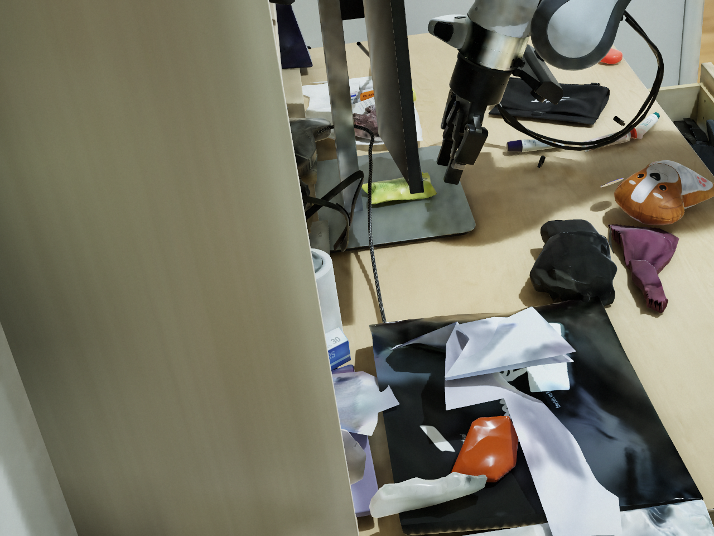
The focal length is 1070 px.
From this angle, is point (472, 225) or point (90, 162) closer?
point (90, 162)

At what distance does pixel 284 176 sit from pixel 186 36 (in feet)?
0.409

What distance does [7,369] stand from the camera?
0.817 meters

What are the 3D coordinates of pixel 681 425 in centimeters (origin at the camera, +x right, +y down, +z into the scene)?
(33.5, 16.2, 109.8)

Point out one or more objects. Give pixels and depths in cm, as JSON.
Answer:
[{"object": "plush toy", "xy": [660, 181], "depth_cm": 137.9}, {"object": "purple cloth", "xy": [652, 244], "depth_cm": 133.1}, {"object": "black cloth", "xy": [567, 277], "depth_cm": 125.9}]

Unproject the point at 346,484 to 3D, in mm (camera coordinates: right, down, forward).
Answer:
(-10, 193, 949)

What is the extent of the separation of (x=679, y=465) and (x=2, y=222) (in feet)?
2.181

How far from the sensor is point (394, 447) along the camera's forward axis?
1.062 meters

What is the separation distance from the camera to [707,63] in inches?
79.12

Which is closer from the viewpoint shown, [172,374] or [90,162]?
[90,162]

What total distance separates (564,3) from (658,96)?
822 millimetres

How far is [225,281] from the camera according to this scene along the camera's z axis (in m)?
0.814

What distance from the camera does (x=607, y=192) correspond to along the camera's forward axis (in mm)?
1481

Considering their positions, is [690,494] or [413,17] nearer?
[690,494]

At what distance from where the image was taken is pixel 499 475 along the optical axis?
1015mm

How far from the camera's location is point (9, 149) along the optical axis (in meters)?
0.736

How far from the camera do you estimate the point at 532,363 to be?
3.525 feet

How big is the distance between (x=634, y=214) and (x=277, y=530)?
0.665 meters
